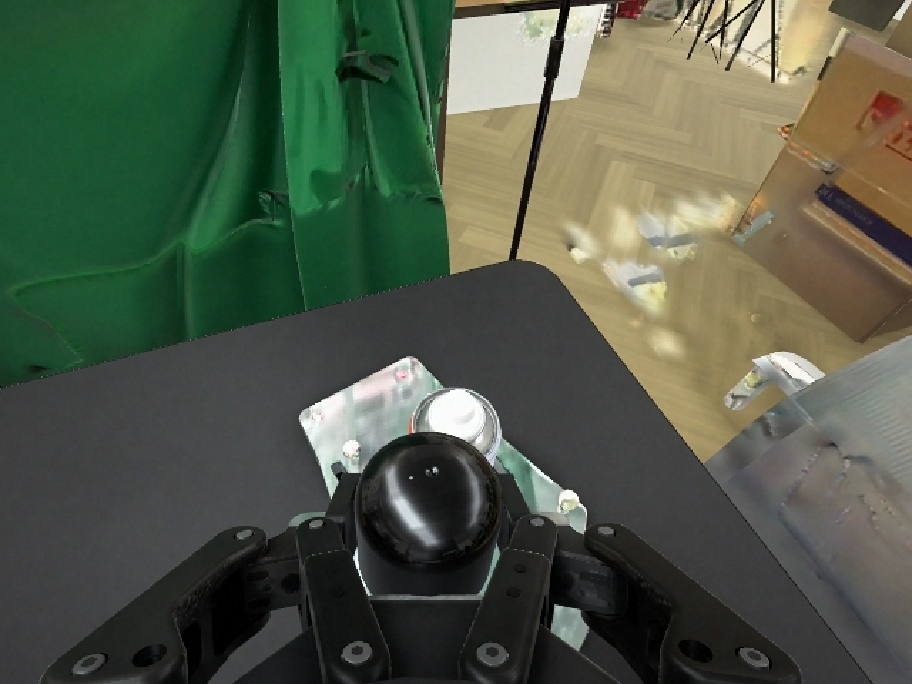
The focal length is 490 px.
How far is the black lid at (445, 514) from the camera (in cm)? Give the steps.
Physical span ≈ 4.8 cm
Endpoints: (354, 514), (501, 514)
Apparent span = 501 - 354 = 147 px
Distance = focal length · physical span / apparent span = 490 · 4.8 / 147 = 16.0 cm
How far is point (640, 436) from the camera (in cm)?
46.0
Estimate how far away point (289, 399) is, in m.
0.471
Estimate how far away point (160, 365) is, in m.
0.490
